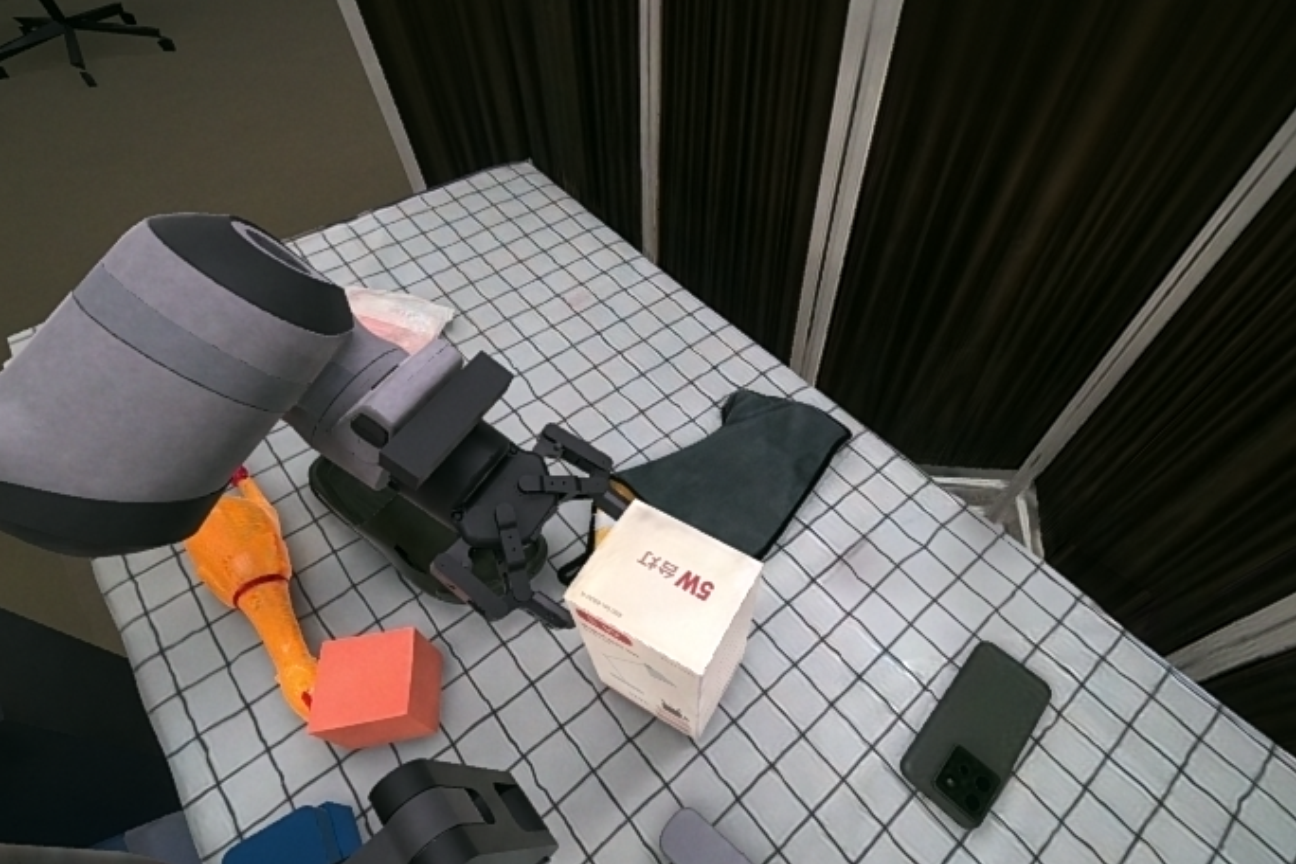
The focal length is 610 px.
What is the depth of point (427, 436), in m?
0.353
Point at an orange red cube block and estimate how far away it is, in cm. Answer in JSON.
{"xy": [372, 692], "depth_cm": 45.7}
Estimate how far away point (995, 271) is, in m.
0.887
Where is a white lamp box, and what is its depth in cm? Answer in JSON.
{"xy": [671, 624], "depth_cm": 36.7}
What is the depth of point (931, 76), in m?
0.671
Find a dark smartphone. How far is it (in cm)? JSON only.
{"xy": [986, 745], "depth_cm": 51.6}
